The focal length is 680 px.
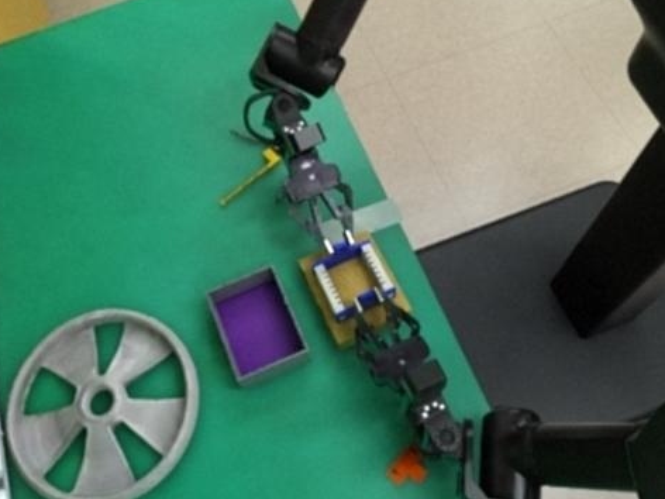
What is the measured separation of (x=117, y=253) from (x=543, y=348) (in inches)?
40.72

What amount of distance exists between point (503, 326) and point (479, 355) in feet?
0.318

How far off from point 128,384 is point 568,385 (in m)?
1.038

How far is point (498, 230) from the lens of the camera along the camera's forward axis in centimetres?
178.6

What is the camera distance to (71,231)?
1173mm

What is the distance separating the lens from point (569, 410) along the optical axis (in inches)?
63.07

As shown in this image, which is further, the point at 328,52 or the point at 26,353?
the point at 26,353

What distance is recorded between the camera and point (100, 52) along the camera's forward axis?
1331 mm

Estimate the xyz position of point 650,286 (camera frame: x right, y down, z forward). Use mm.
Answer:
(619, 71, 1366)

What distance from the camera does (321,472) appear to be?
100.0 centimetres

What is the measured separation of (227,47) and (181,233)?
0.412 m

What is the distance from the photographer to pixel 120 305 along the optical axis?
1.115m

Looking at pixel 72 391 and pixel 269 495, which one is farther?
pixel 72 391

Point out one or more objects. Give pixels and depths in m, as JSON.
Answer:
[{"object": "gray wheel", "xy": [37, 446], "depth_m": 1.019}, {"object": "container", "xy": [258, 353], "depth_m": 1.068}]

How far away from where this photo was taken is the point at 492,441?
35.40 inches

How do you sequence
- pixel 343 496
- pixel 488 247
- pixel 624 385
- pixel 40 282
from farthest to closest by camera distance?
pixel 488 247 > pixel 624 385 > pixel 40 282 > pixel 343 496

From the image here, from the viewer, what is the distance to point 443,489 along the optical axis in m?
0.985

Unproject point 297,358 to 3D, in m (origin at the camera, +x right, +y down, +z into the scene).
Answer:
(-0.053, 0.162, 1.021)
